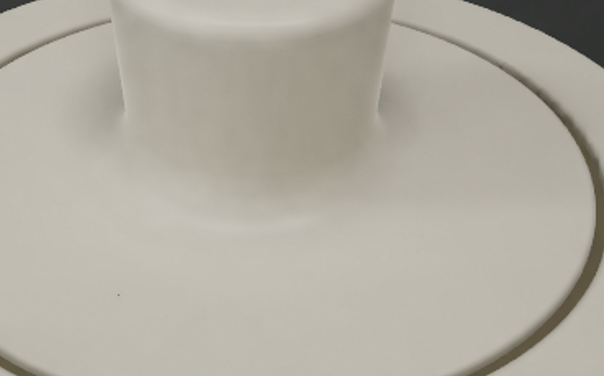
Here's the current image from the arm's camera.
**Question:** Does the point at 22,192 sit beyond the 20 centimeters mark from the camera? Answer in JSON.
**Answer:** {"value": false}

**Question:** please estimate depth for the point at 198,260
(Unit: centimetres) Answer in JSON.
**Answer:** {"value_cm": 9.5}

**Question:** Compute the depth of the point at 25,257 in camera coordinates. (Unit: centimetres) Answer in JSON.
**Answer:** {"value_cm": 9.6}

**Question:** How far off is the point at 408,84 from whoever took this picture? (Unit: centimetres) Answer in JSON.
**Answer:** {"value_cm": 11.8}

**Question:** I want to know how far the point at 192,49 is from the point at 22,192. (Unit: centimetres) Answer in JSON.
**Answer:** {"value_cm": 2.3}

